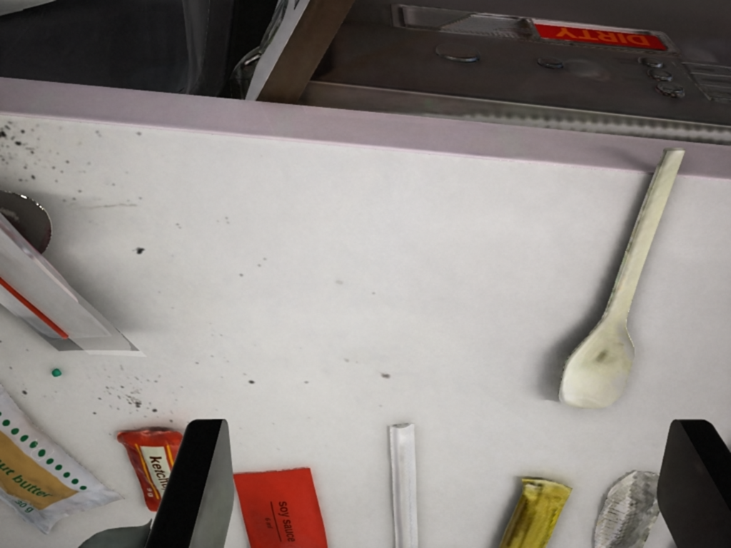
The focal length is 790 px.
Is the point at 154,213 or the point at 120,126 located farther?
the point at 154,213

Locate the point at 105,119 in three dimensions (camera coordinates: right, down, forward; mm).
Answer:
(-113, -67, 344)

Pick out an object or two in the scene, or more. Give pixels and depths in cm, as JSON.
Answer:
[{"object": "cream spoon", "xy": [595, 372], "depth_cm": 42.0}, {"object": "peanut butter packet", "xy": [44, 464], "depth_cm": 45.3}, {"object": "yellow packet", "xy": [549, 502], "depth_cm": 47.0}, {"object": "white wrapped straw", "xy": [405, 475], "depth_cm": 45.9}]

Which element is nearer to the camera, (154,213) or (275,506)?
(154,213)

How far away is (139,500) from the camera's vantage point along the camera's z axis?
0.481 metres

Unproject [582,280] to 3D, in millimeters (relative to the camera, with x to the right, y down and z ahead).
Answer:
(106, 3, 387)

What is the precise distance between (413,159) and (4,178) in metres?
0.185

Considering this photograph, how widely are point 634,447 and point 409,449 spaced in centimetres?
12.9

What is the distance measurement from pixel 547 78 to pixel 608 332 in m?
0.133

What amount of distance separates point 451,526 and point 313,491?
0.091 metres

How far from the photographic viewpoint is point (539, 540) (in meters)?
0.484

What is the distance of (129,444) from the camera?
1.468ft

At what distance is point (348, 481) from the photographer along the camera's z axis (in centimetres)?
47.0

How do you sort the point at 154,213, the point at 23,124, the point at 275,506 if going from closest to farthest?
the point at 23,124, the point at 154,213, the point at 275,506

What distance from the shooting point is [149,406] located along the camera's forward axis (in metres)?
0.437

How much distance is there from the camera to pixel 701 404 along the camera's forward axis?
43.3cm

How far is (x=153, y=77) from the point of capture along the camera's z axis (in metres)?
0.718

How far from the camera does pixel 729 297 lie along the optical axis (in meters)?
0.392
